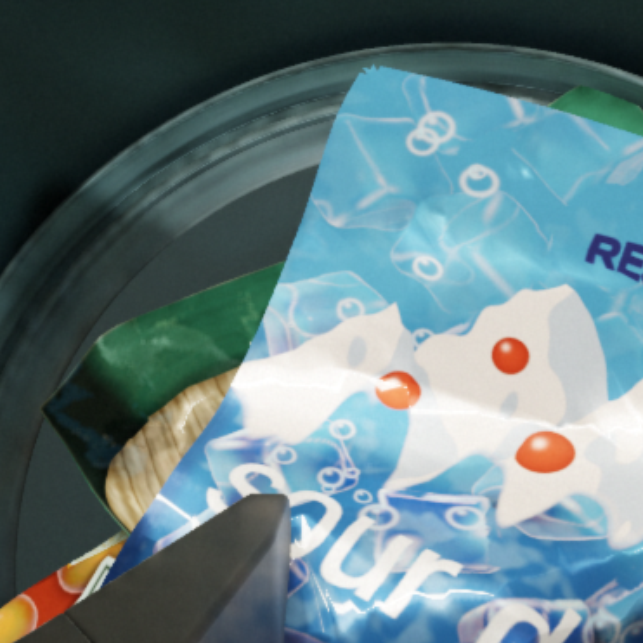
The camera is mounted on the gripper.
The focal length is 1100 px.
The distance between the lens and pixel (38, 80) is 248 mm.
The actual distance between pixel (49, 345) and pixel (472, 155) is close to 150 mm.
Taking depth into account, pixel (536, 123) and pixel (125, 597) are 78 mm apart.
